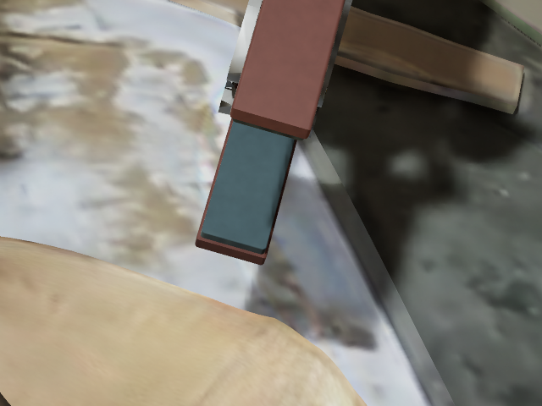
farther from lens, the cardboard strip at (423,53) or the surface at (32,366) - the cardboard strip at (423,53)
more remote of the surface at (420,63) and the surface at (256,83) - the surface at (420,63)
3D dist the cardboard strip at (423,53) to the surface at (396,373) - 16.1 cm
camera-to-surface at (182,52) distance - 62.6 cm
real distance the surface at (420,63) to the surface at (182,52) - 9.6 cm
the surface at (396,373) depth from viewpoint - 54.4 cm
